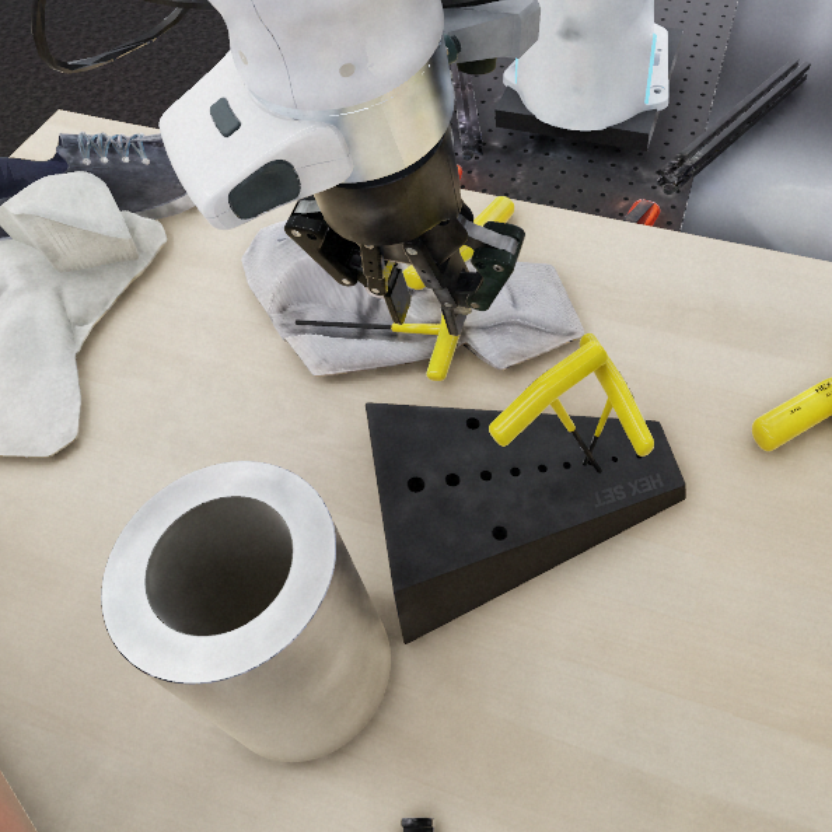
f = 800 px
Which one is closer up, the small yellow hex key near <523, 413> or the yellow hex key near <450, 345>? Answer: the small yellow hex key
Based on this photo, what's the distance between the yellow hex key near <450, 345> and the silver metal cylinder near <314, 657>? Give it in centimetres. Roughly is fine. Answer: 28 cm
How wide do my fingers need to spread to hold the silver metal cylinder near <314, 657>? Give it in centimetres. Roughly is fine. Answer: 10 cm
